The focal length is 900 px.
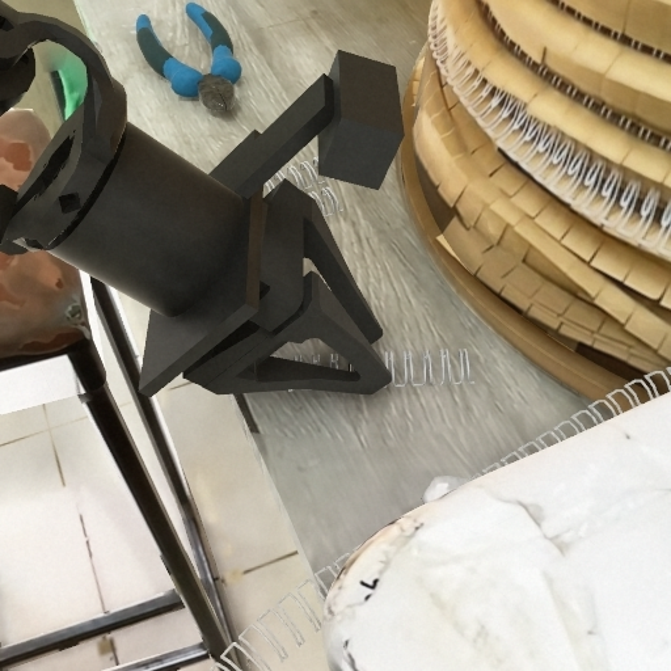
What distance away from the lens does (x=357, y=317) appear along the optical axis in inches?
16.23

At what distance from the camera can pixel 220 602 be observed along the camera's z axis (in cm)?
130.6

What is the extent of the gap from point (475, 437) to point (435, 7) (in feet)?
0.746

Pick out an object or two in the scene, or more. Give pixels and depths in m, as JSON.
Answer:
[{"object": "blue handled pliers", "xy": [190, 80], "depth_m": 0.570}]

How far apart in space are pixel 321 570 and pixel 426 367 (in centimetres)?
11.6

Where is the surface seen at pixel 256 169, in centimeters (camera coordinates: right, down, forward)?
(-2.8, -5.9, 32.0)

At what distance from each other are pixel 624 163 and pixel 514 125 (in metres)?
0.062

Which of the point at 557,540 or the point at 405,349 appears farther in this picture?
the point at 405,349

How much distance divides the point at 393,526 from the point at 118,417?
0.519 m

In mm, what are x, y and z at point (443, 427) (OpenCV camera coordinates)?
(47, 40, 395)

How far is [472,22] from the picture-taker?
41.0 centimetres

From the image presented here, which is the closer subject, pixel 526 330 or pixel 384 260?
pixel 526 330

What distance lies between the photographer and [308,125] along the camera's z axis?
0.306 meters

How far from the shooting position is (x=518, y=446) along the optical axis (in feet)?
1.269

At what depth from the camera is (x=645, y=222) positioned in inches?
13.95

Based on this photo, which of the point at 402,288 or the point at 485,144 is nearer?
the point at 485,144

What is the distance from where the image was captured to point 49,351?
0.658 metres

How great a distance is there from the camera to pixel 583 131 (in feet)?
1.170
